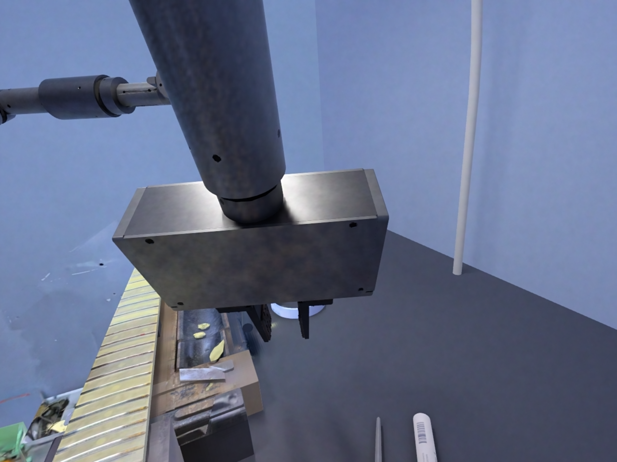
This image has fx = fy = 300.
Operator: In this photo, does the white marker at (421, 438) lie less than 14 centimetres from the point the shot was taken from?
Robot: No.
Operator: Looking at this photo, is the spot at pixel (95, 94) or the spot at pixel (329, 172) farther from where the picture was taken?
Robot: The spot at pixel (95, 94).
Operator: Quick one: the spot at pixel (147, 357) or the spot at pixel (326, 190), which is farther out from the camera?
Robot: The spot at pixel (147, 357).
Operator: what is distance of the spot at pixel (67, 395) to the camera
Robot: 112.7 centimetres.
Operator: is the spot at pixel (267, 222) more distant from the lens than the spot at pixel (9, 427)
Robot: No.
